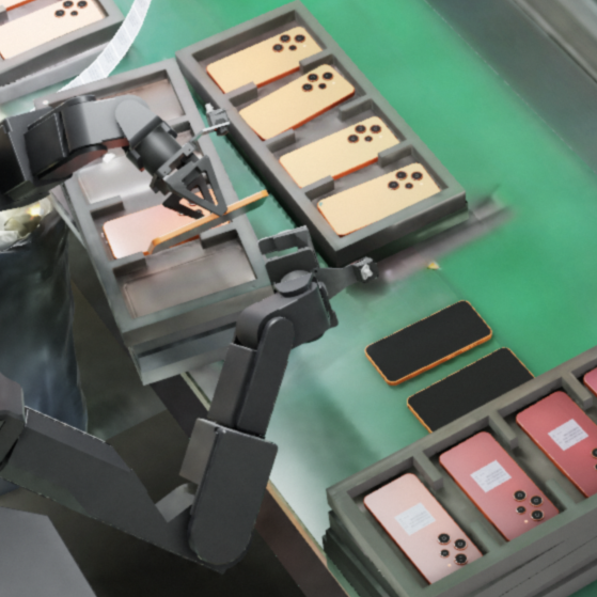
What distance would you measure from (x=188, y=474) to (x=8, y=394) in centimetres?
26.9

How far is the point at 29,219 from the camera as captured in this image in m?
4.228

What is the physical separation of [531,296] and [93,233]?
0.626 m

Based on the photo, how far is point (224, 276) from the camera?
3727mm

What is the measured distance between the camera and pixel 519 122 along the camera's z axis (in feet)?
13.243

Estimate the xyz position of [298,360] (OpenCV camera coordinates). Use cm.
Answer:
(0.0, 8.7, 376.6)

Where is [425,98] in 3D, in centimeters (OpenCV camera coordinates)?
(19.4, -30.4, 408.5)

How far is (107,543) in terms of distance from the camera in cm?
449.6

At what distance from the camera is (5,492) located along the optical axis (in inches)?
180.28

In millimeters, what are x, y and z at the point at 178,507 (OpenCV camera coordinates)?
(-150, 263, 3369)

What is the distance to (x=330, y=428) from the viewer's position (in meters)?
3.681

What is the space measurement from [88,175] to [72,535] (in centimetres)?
85.9

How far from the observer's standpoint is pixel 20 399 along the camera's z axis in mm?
3275

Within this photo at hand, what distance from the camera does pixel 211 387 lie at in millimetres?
3747

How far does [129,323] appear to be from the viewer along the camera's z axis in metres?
3.664

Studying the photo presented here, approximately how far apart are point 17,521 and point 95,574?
0.890 feet

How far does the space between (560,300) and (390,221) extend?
0.875ft
